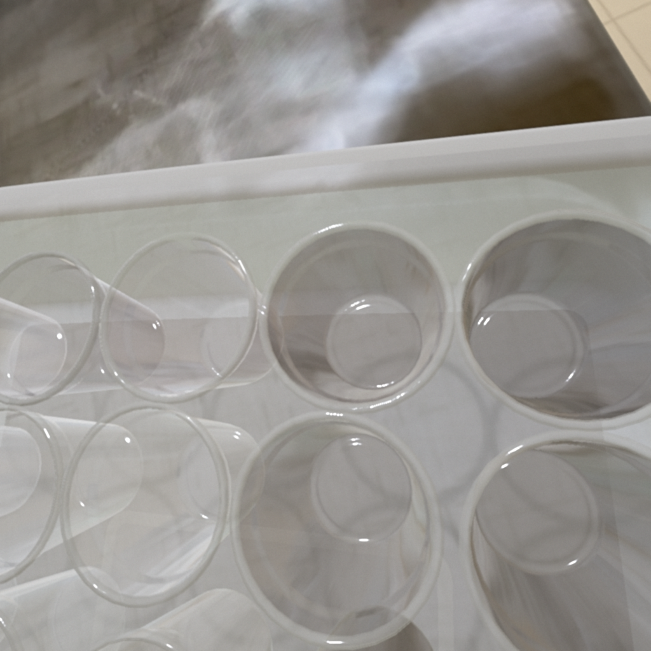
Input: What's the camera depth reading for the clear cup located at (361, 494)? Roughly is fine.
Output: 11 cm
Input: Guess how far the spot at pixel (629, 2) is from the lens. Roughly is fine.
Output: 96 cm
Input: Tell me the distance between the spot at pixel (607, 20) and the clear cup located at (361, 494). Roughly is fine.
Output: 136 cm
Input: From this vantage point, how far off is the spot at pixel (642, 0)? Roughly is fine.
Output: 95 cm
